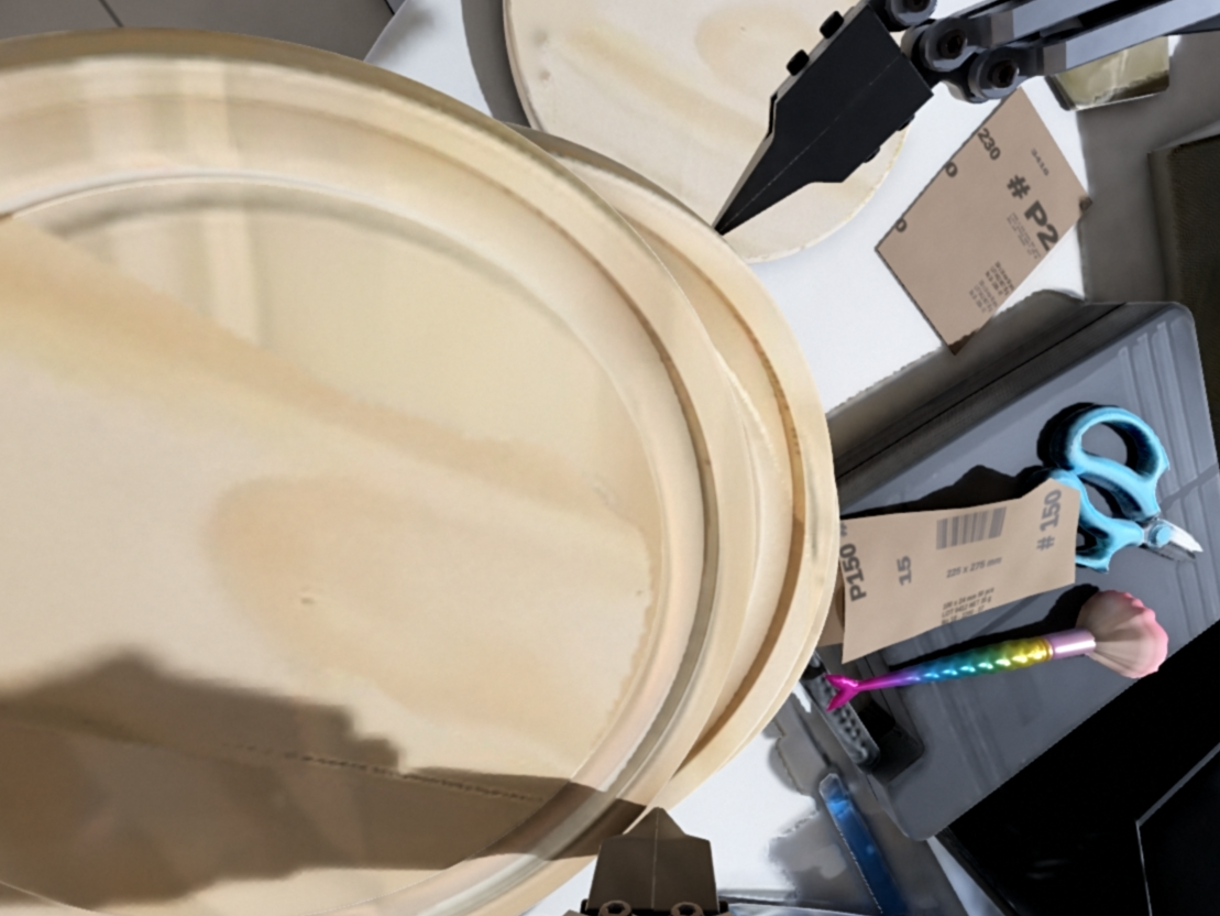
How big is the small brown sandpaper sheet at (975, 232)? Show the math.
Real span: about 12.8 cm
Opposite edges: (914, 300), (1057, 144)
Apparent span = sqrt((1057 - 914)^2 + (300 - 144)^2) = 212 px
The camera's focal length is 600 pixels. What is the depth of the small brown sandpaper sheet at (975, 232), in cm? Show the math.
Depth = focal length * real span / apparent span = 600 * 12.8 / 212 = 36.2 cm
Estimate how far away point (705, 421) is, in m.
0.14
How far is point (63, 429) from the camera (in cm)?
10.6
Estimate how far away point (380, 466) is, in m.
0.12
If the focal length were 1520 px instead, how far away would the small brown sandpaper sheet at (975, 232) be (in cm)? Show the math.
Depth = focal length * real span / apparent span = 1520 * 12.8 / 212 = 91.8 cm
